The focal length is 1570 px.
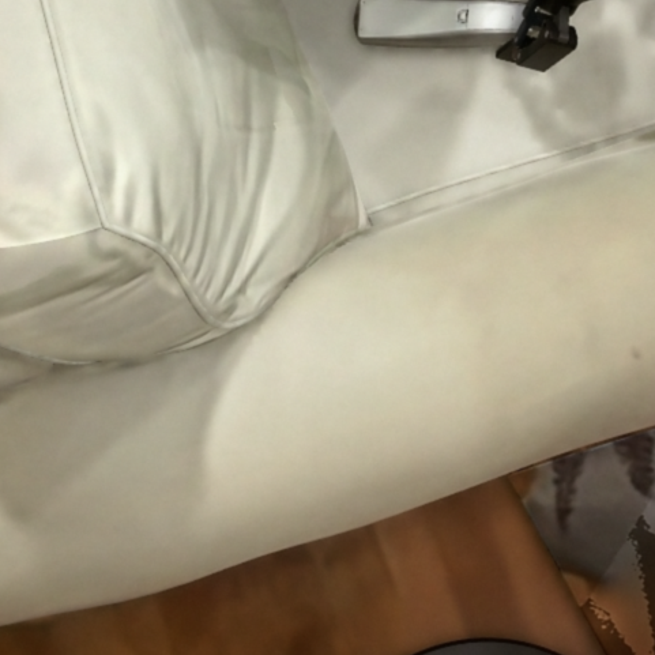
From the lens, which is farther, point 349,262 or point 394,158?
point 394,158

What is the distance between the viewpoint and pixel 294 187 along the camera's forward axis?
123.1 cm

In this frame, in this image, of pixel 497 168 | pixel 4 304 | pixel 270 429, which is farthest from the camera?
pixel 497 168

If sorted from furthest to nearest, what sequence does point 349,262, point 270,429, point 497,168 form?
point 497,168 → point 349,262 → point 270,429

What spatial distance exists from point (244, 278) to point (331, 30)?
15.12 inches

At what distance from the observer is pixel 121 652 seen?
5.803 ft

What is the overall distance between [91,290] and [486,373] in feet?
0.978

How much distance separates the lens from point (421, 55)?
1.426m

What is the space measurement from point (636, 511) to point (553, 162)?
505mm

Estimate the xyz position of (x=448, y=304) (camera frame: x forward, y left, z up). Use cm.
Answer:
(116.1, -8.9, 1.7)

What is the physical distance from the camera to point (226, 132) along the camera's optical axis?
115.5 centimetres

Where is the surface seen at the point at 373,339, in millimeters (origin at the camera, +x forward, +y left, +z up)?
(1156, -34, -9)

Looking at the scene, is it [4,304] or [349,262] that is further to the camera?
[349,262]

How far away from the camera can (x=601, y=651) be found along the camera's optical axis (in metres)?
1.727

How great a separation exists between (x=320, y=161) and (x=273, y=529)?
0.302 meters

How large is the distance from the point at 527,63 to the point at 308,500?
16.81 inches

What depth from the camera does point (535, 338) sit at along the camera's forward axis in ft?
3.762

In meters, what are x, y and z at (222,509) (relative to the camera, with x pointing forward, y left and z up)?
(1.149, 0.077, -0.134)

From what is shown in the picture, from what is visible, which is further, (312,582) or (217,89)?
(312,582)

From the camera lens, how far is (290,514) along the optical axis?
116.8cm

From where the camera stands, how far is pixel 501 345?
45.14 inches

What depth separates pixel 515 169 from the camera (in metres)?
1.398

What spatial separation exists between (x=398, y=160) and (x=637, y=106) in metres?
0.217
